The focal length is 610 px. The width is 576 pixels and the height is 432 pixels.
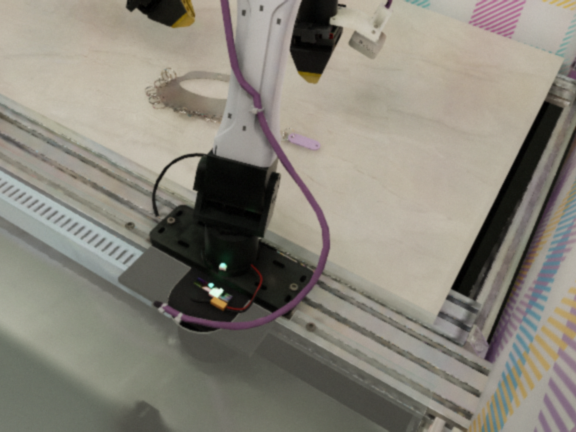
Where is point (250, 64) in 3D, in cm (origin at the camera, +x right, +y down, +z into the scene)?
(-3.5, -14.3, 57.5)

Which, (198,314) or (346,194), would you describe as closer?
(198,314)

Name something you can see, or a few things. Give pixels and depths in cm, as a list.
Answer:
- grey metal plate (184, 105): 92.9 cm

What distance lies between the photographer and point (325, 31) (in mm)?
804

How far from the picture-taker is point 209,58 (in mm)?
1031

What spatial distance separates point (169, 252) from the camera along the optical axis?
2.403 feet

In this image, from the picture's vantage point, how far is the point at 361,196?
2.747 feet

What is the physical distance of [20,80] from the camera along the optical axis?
0.935 metres

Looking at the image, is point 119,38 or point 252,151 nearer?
point 252,151

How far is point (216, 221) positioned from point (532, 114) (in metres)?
0.620

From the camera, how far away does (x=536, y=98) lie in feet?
3.447

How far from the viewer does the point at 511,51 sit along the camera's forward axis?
1.152m

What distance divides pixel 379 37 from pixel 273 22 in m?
0.314

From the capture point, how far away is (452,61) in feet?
3.627

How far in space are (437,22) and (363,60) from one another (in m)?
0.228

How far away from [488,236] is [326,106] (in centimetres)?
109.2

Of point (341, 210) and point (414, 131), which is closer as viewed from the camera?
point (341, 210)

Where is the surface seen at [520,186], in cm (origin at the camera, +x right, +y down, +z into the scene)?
(78.0, -9.9, 206.0)
